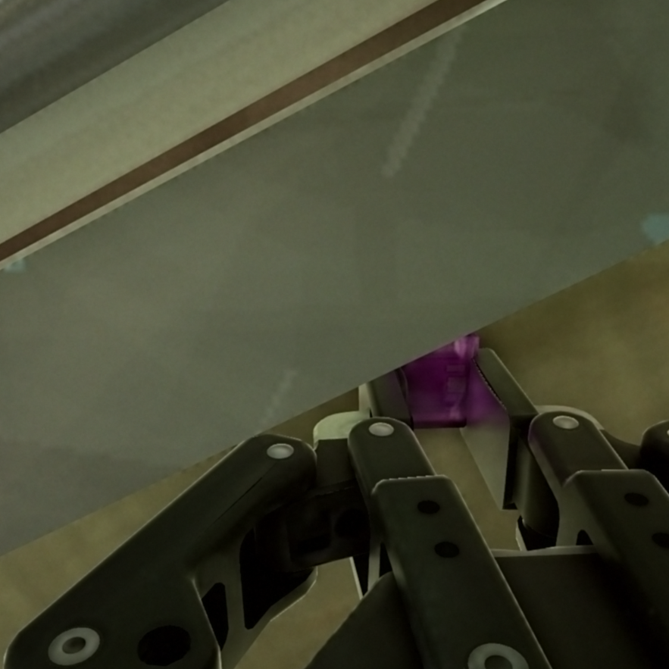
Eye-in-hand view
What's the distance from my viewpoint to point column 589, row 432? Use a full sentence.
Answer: Point column 589, row 432 has a depth from the camera of 12.3 cm.
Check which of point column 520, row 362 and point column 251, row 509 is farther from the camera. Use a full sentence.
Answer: Of point column 520, row 362 and point column 251, row 509, the one with the larger depth is point column 520, row 362.
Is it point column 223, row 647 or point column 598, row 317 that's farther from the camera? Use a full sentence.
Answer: Looking at point column 223, row 647 and point column 598, row 317, the one further back is point column 598, row 317.
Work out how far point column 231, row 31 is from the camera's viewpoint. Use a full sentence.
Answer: From the viewpoint of this photo, point column 231, row 31 is 4.2 cm away.
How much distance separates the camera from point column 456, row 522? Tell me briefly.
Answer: The camera depth at point column 456, row 522 is 9.2 cm.
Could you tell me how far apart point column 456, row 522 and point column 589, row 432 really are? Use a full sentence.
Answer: A string stretched from point column 456, row 522 to point column 589, row 432 would measure 4.3 cm.
